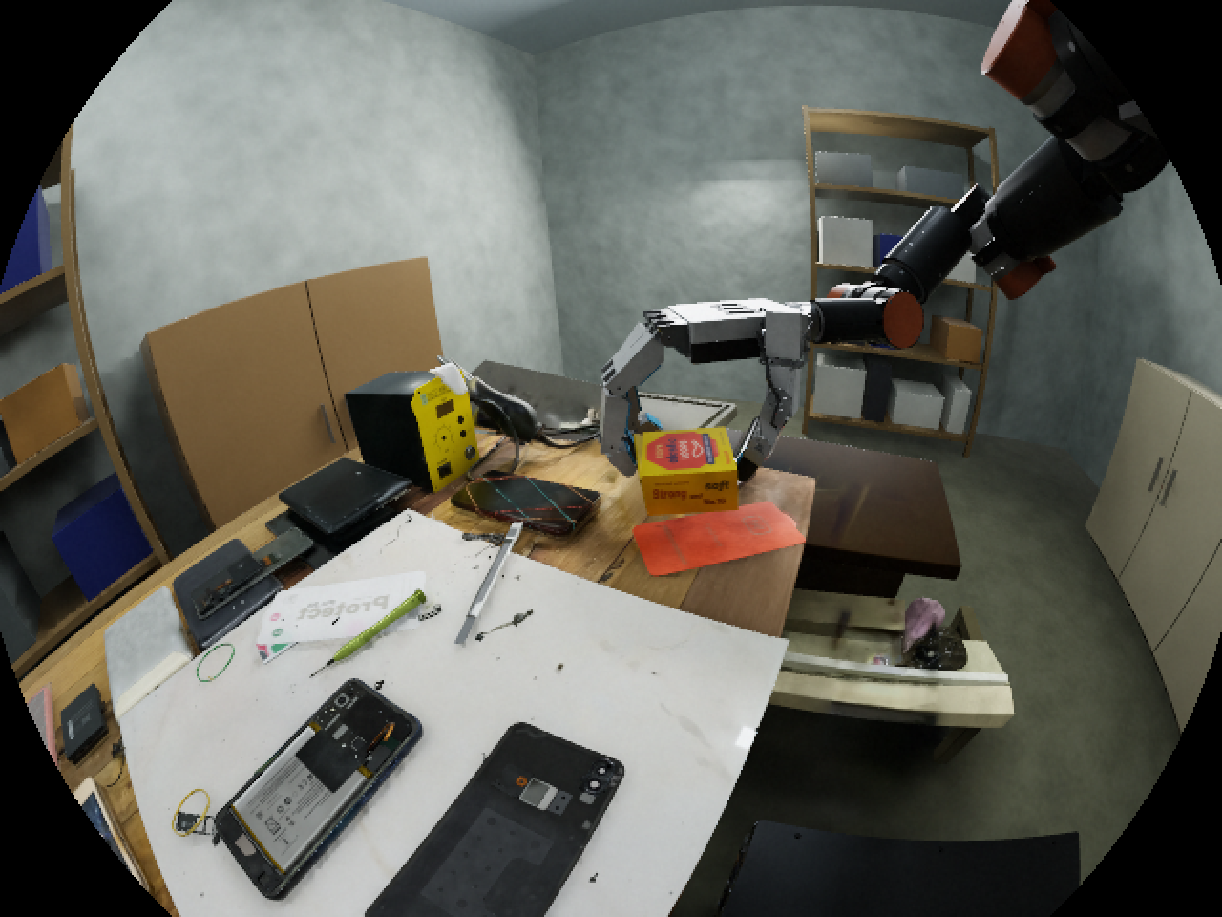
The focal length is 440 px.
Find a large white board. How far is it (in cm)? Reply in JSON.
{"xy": [577, 667], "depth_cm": 26.3}
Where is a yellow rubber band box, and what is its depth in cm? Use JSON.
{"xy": [680, 455], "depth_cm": 39.0}
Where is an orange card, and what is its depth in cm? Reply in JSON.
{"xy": [722, 539], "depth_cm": 39.3}
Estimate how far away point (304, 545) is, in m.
0.397
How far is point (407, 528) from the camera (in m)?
0.422
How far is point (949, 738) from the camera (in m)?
0.634
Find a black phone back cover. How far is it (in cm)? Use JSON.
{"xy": [539, 807], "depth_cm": 17.4}
